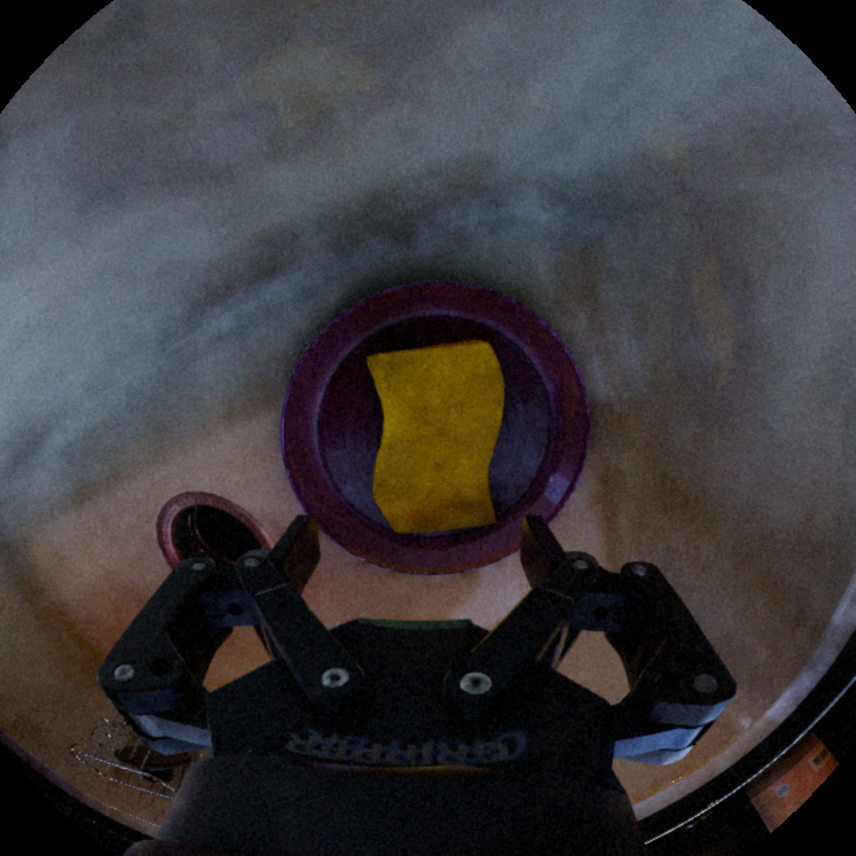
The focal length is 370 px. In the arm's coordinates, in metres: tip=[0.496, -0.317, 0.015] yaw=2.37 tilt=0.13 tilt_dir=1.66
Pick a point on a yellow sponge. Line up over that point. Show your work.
Yellow sponge: at (421, 411)
Going straight down, the gripper lands at: (411, 475)
Error right in the image ≈ 0.007 m
Error up in the image ≈ 0.037 m
Image right, in the arm's axes = (cos(yaw), sin(yaw)) = (cos(2.37), sin(2.37)) = (-0.717, 0.697)
Image up, in the arm's axes = (-sin(yaw), cos(yaw)) = (-0.697, -0.717)
Move = error right × image right + error up × image up = 0.007 × (-0.717, 0.697) + 0.037 × (-0.697, -0.717) = (-0.031, -0.022) m
Goal = tip + move = (0.496, -0.317) + (-0.031, -0.022) = (0.465, -0.339) m
Distance to move = √((-0.031)² + (-0.022)²) = 0.038 m
Lined up before moving (within 0.02 m)? 0.038 ≥ 0.02, so no
